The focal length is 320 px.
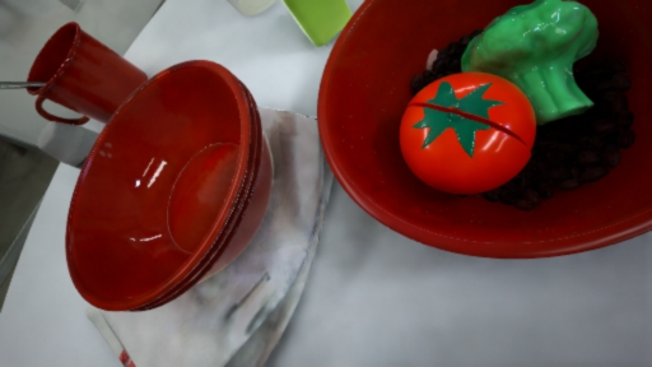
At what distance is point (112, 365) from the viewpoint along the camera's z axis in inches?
10.13

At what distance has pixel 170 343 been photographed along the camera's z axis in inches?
8.34

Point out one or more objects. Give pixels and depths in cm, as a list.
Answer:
- red toy tomato (481, 106): 13.5 cm
- red mug (83, 74): 32.0 cm
- red bowl (234, 246): 18.5 cm

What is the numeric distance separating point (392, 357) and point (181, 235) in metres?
0.171

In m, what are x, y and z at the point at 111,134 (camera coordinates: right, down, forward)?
(-0.164, -0.038, 0.248)

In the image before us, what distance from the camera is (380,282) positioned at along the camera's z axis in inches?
7.15

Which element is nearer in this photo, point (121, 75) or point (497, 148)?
point (497, 148)

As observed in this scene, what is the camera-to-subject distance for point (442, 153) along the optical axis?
0.459 ft

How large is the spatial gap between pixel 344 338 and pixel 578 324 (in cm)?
10.9

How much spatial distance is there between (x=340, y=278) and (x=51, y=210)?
393mm

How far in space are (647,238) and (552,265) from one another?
37 mm

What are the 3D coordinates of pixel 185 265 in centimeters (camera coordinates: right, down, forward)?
(-6.9, 4.0, 15.9)

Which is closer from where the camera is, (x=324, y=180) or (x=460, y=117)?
(x=460, y=117)

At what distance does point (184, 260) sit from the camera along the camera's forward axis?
9.03 inches

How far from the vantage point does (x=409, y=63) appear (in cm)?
20.0

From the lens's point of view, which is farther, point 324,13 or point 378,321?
point 324,13

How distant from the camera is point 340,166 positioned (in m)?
0.151

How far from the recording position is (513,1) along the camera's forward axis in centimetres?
17.6
